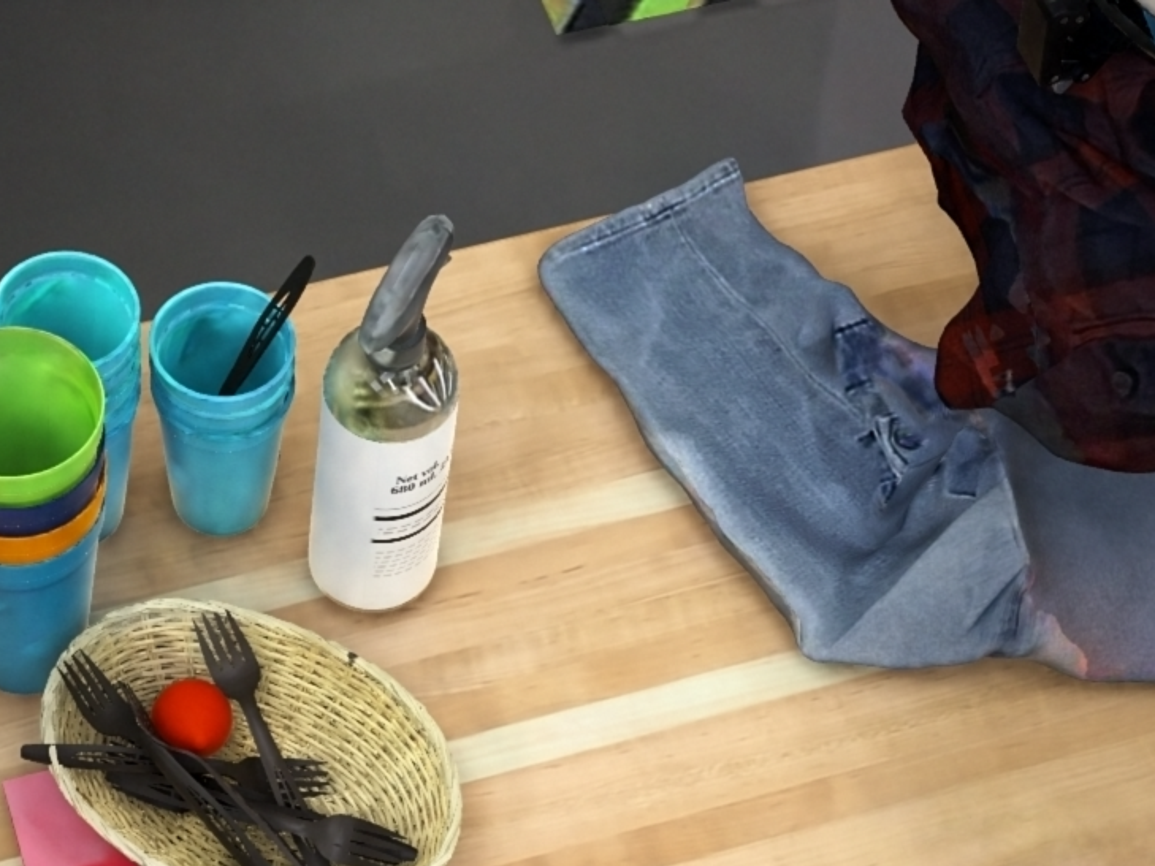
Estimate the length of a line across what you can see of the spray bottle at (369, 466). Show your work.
Physical span ≈ 6.9 cm
Endpoints: (317, 462), (448, 474)
Span in pixels = √((448 - 317)² + (474 - 462)²) = 132 px
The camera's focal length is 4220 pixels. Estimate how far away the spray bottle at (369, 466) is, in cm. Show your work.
Distance from the camera = focal length · physical span / span in pixels = 4220 · 6.9 / 132 = 220.6 cm
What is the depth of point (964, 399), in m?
2.194
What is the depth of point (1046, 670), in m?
2.307
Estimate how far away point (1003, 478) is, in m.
2.246
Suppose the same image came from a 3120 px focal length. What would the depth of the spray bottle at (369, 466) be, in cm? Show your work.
Distance from the camera = focal length · physical span / span in pixels = 3120 · 6.9 / 132 = 163.1 cm
